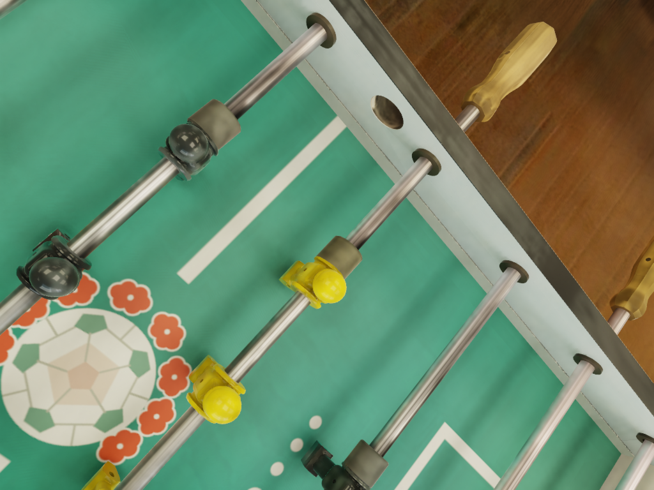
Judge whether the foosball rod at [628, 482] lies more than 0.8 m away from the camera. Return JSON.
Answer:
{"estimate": false}
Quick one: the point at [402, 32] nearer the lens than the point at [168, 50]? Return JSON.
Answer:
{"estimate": false}
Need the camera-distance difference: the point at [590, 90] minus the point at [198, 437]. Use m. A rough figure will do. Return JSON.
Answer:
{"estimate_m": 1.20}
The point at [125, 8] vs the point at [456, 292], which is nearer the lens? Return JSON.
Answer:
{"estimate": "point at [125, 8]"}
